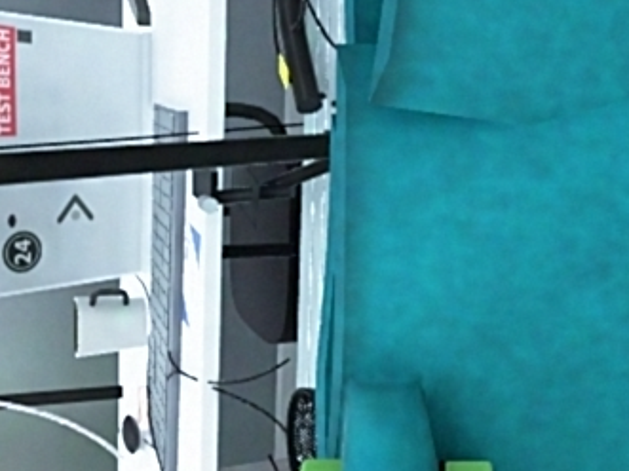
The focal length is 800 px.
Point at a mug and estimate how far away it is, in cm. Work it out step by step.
Pixel: (118, 316)
Endpoints: (74, 322), (147, 322)
Size in the image = 147 - 74 = 73 px
Physical size ≈ 10.0 cm
Depth = focal length * physical size / size in the image = 800 * 10.0 / 73 = 109.6 cm
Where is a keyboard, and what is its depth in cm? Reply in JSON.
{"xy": [170, 331], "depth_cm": 95.8}
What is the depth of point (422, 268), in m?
0.106
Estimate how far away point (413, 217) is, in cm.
10.6
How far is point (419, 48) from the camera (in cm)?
9.9
